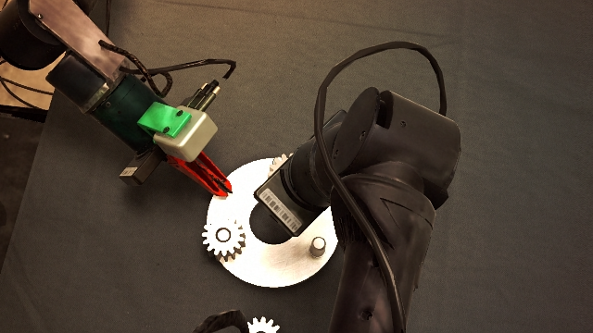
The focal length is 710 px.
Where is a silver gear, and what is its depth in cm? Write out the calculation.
Position in the image: (240, 237)
Edges: (202, 243), (244, 232)
Apparent size = √((244 − 202)² + (243 − 232)²) = 43 px
Actual size ≈ 4.2 cm
Depth = focal length × actual size ÷ apparent size = 710 × 4.2 ÷ 43 = 69.3 cm
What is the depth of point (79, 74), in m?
0.635
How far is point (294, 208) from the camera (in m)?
0.581
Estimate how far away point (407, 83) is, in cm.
79.4
